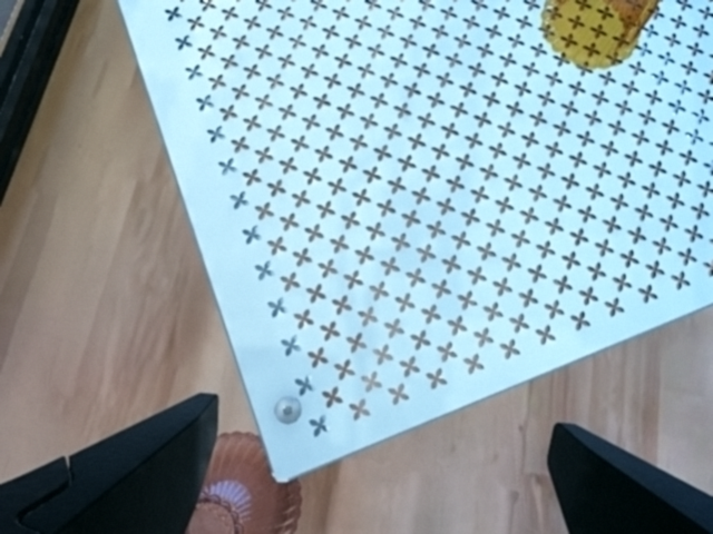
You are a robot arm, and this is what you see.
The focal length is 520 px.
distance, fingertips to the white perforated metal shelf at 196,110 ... 5.2 inches
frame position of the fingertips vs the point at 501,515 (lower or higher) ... Higher
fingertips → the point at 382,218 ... 3.4 inches
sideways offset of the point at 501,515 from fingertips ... Right by 2.9 inches
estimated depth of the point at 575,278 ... 6.9 inches
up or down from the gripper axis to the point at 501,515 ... Down
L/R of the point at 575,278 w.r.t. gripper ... Right
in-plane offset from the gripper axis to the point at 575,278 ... Right by 2.7 inches, then up by 0.5 inches
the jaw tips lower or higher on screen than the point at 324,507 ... Higher
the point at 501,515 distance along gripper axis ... 5.8 inches
